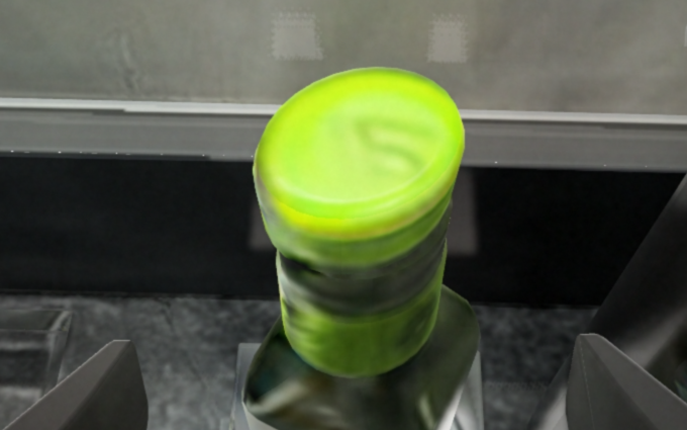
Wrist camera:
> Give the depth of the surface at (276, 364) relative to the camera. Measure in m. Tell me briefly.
In camera coordinates, the surface at (276, 364) has a depth of 0.173 m.
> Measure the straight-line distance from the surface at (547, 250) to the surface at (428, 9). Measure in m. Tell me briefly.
The distance from the surface at (547, 250) to the surface at (428, 9) is 0.114 m.
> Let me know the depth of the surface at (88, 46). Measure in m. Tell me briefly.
The z-distance from the camera to the surface at (88, 46) is 0.255 m.
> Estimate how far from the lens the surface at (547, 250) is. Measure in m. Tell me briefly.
The camera is separated from the surface at (547, 250) by 0.308 m.
